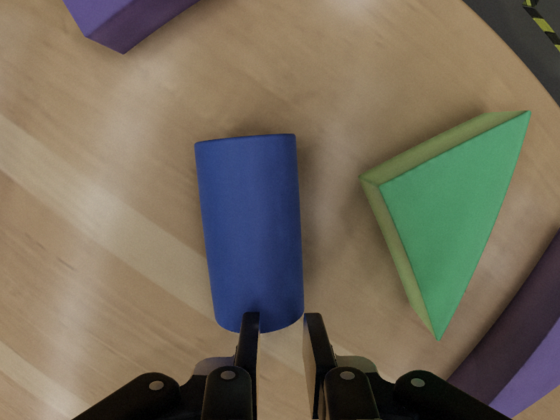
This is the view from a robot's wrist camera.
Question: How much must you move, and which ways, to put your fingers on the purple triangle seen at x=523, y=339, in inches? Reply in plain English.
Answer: The displacement from the fingertips to the purple triangle seen at x=523, y=339 in the end-effector frame is 5.0 inches to the right, 0.7 inches down and 0.5 inches forward.

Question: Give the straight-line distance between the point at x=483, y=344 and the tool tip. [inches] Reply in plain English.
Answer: Measured at the fingertips, my distance to the point at x=483, y=344 is 5.0 inches.

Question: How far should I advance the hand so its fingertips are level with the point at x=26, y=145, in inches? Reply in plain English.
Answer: The forward offset of the point at x=26, y=145 from the gripper's fingertips along the gripper's axis is 1.7 inches.

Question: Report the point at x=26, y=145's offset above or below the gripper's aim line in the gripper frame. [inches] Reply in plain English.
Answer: In the end effector frame, the vertical misalignment between the approach axis and the point at x=26, y=145 is 3.1 inches up.

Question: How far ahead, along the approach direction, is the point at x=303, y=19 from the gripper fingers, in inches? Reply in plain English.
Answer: The axial distance from the jaws to the point at x=303, y=19 is 1.6 inches.

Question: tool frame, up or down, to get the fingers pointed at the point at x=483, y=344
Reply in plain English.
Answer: In the gripper frame, pointing straight at the point at x=483, y=344 requires the gripper to move down.

